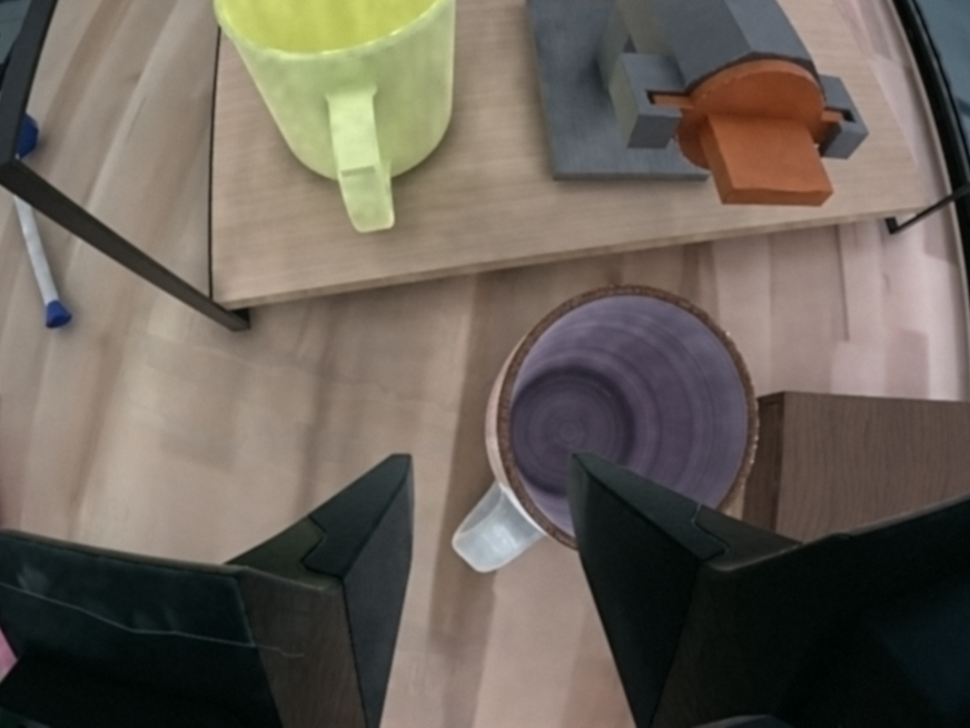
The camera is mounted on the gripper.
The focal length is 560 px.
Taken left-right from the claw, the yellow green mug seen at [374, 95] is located 3.3 centimetres to the left.
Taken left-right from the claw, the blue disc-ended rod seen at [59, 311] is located 22.2 centimetres to the left.
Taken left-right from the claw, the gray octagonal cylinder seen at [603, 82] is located 6.5 centimetres to the right.
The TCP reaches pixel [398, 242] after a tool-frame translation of 3.0 centimetres to the left, 3.4 centimetres up and 13.8 centimetres forward.
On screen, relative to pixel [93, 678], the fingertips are higher.
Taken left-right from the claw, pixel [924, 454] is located 21.6 centimetres to the right.
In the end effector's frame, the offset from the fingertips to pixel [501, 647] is 1.7 centimetres to the right, 14.9 centimetres down and 9.5 centimetres forward.
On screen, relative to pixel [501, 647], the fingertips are higher.
